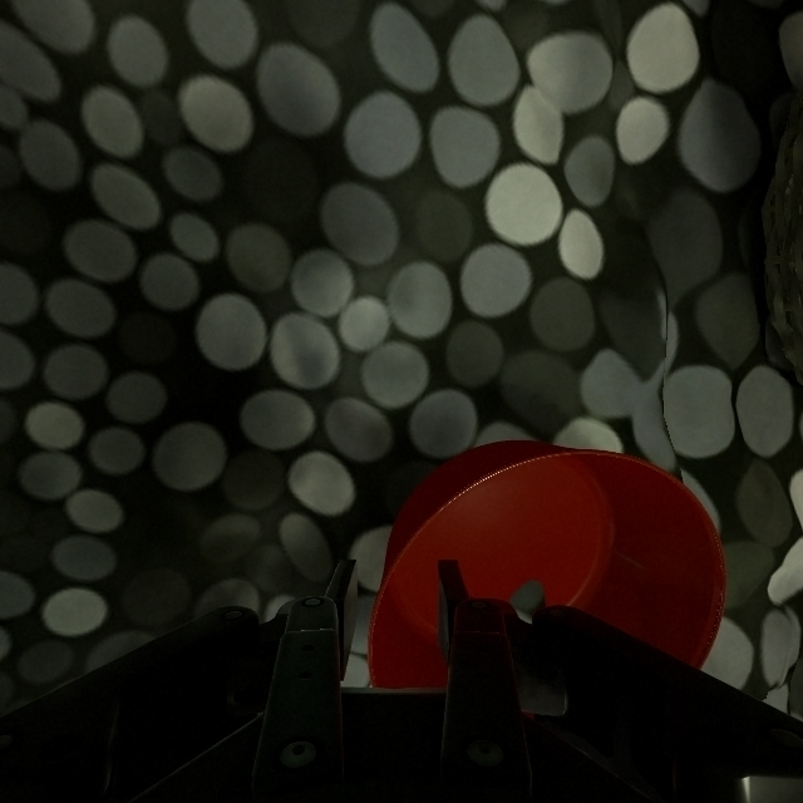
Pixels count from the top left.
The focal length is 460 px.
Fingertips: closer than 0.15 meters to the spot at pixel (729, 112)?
No.
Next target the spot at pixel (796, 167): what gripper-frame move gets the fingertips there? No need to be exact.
0.16 meters to the right, then 0.16 meters up, then 0.02 meters forward.
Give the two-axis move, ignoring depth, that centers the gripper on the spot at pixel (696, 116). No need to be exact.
0.12 meters to the right, then 0.18 meters up.
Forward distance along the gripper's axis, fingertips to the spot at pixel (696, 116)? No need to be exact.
About 0.02 meters.
